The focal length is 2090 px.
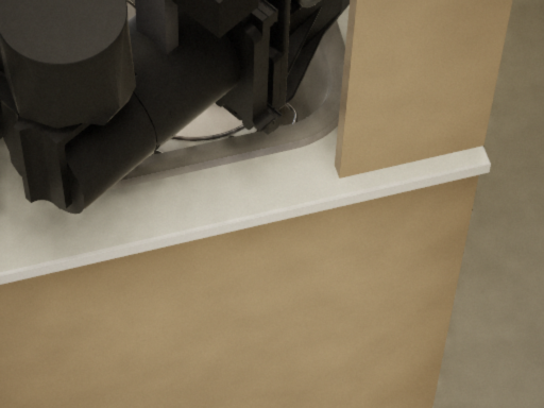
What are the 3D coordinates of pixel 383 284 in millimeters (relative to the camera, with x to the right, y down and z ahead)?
(63, 46, 1190)

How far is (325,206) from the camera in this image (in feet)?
3.55

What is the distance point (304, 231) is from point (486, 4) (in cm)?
18.5

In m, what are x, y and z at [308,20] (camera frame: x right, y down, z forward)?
(0.018, -0.092, 1.054)

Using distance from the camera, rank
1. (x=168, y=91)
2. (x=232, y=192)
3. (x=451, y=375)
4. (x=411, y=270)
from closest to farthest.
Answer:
(x=168, y=91)
(x=232, y=192)
(x=411, y=270)
(x=451, y=375)

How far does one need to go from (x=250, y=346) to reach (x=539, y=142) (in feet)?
2.56

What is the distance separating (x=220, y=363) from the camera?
3.984ft

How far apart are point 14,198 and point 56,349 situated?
0.11 meters

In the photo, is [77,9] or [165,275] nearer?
[77,9]

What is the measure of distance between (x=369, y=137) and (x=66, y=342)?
0.21m

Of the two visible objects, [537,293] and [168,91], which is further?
[537,293]

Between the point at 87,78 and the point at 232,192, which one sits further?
the point at 232,192

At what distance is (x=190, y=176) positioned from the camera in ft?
3.55

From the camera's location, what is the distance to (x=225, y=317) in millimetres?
1170

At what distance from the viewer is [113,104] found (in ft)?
3.05

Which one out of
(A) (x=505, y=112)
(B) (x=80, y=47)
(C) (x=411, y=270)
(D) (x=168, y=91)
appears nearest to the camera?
(B) (x=80, y=47)

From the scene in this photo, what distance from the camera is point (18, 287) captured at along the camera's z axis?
1082 millimetres

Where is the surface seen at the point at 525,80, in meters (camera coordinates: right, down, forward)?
(0.239, -0.117, 1.968)

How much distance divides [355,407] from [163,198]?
0.29m

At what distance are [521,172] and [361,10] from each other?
96.4cm

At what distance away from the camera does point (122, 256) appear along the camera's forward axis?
1.07 m

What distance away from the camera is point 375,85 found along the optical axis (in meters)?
1.02

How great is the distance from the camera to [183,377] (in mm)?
1215
